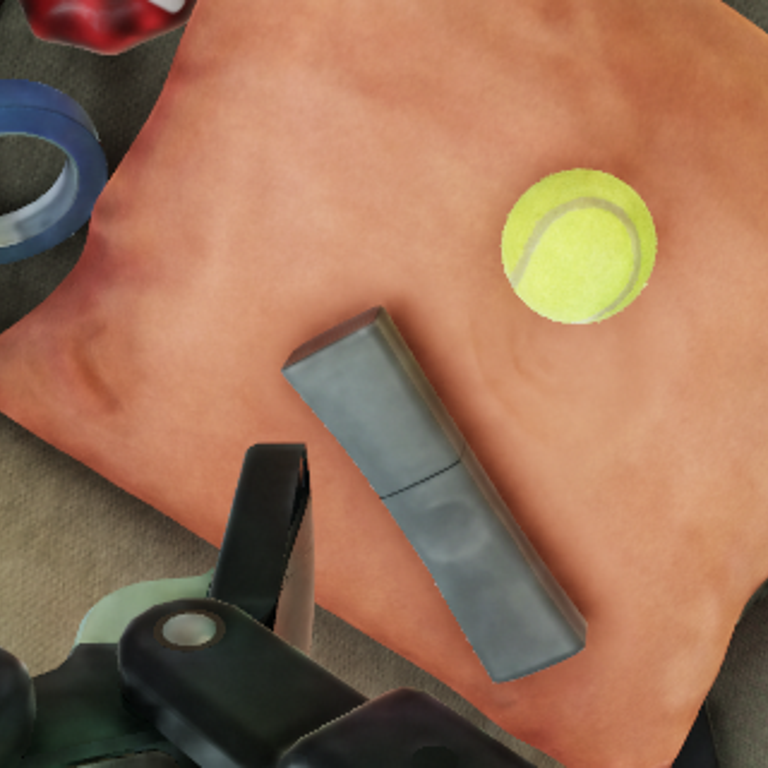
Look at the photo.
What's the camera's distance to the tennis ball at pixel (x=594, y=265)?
around 53.8 cm
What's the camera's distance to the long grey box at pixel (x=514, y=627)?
around 63.0 cm
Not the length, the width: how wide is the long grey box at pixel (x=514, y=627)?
around 4.7 cm
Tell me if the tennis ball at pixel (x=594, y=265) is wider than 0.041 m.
yes
